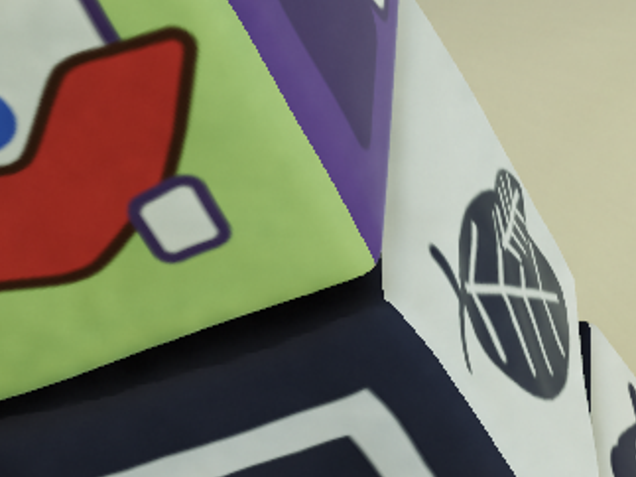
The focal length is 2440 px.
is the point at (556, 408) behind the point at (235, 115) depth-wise yes
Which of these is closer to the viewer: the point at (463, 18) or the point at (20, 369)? the point at (20, 369)
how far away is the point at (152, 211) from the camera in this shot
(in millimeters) approx. 335 mm
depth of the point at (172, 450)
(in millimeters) approx. 366 mm
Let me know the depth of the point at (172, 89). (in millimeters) approx. 320 mm
